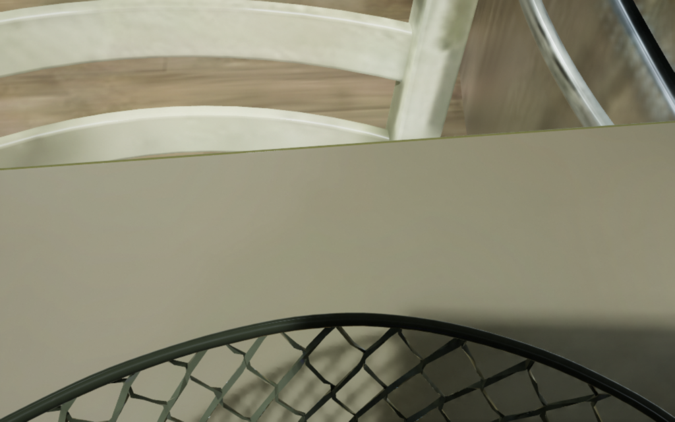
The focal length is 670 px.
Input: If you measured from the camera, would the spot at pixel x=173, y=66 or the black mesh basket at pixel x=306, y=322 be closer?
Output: The black mesh basket at pixel x=306, y=322.
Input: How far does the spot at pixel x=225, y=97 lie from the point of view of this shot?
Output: 155.2 cm.
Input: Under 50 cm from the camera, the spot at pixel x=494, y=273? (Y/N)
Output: Y.
